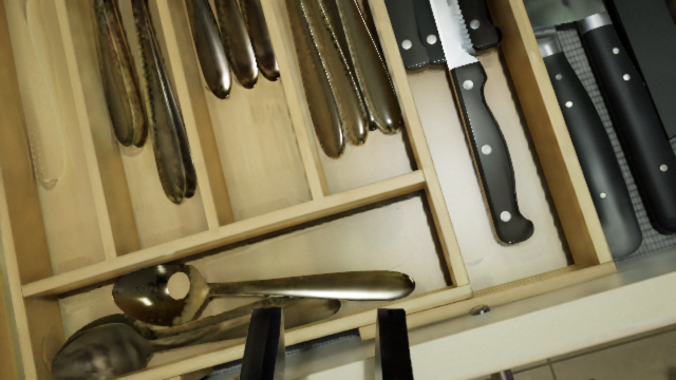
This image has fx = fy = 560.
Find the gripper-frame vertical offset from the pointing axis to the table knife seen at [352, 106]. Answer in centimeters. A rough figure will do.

down 2 cm

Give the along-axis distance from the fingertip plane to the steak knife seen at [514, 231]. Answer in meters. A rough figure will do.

0.15 m

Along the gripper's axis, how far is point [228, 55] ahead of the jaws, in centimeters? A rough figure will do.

23 cm

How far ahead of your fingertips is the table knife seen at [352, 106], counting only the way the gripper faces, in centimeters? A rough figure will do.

20 cm

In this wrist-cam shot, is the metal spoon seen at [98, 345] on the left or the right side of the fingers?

left

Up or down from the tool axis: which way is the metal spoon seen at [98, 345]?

down

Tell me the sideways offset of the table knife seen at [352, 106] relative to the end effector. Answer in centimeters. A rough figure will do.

right 1 cm

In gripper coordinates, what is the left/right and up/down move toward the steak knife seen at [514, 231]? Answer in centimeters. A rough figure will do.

right 10 cm, down 7 cm

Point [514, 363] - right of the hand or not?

yes

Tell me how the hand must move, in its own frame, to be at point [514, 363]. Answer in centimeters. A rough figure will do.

right 7 cm, down 7 cm, forward 5 cm

